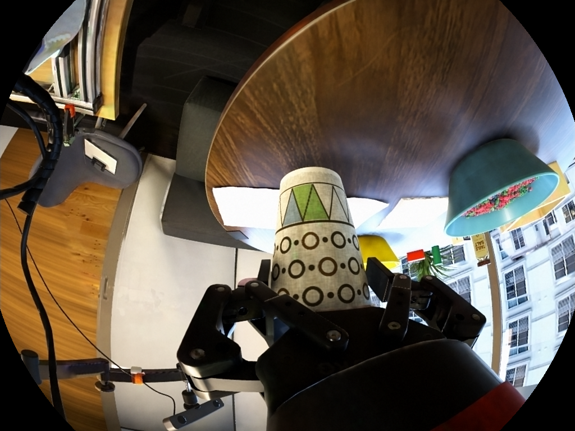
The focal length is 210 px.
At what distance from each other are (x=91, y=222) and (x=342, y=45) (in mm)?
1897

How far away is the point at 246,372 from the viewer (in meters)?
0.060

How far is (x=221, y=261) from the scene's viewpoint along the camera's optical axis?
160.2 centimetres

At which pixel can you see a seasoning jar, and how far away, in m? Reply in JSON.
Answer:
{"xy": [480, 244], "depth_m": 0.400}

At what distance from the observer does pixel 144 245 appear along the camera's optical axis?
1321 mm

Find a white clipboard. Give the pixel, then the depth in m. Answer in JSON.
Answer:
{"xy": [101, 156], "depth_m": 0.877}

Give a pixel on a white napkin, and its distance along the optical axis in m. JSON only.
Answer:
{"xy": [406, 214], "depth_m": 0.311}

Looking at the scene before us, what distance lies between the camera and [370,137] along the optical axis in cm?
16.5

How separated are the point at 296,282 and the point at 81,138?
1464 mm

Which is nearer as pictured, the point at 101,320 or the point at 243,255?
the point at 101,320

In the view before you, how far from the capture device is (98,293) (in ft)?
3.278

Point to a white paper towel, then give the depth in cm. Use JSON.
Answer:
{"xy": [256, 210], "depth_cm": 29.5}

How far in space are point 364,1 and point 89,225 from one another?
6.310 feet

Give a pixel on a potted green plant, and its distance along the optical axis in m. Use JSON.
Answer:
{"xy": [420, 266], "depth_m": 0.871}

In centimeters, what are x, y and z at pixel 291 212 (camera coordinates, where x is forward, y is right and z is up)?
(15.5, 0.3, 0.2)

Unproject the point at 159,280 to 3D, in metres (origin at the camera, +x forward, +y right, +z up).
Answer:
(1.295, -0.954, -0.482)

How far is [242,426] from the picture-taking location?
1.078m

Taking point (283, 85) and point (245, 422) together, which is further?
point (245, 422)

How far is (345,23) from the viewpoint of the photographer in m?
0.077

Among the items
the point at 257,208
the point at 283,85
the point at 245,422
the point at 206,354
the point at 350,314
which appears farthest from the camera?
the point at 245,422

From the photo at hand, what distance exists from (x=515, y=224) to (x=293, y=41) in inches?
19.57

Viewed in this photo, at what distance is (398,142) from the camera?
16.8 cm
